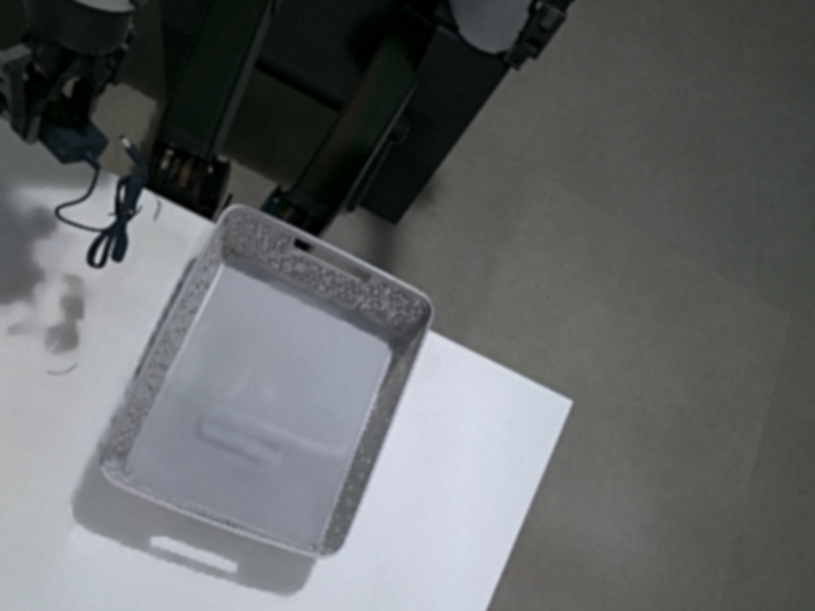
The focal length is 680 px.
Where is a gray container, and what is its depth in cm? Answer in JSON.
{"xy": [268, 360], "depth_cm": 91.7}
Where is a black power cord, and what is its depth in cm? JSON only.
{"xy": [60, 118], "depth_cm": 61.1}
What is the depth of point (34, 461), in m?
0.821
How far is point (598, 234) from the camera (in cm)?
202.0
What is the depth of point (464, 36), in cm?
114.0
